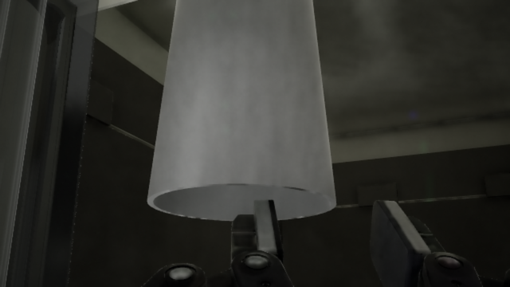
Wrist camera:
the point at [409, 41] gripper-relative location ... 7 cm right, 5 cm up, 11 cm forward.
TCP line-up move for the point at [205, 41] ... 4 cm left, 6 cm up.
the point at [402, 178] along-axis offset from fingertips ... 20 cm.
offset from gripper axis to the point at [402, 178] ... 10 cm right, 6 cm down.
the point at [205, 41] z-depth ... 17 cm.
